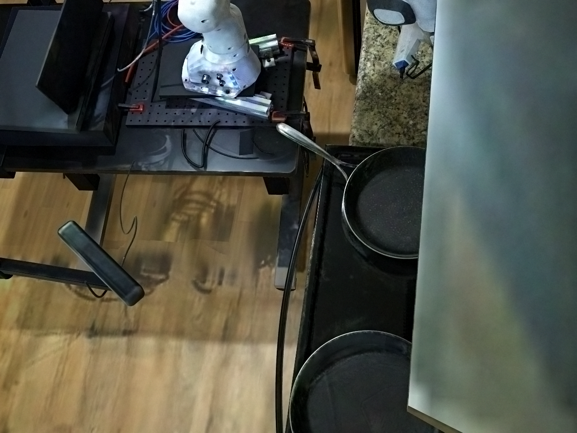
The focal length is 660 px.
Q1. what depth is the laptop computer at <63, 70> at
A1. 1.71 meters

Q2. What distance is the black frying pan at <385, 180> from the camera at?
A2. 1.53 meters

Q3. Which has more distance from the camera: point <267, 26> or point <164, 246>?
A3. Point <164, 246>

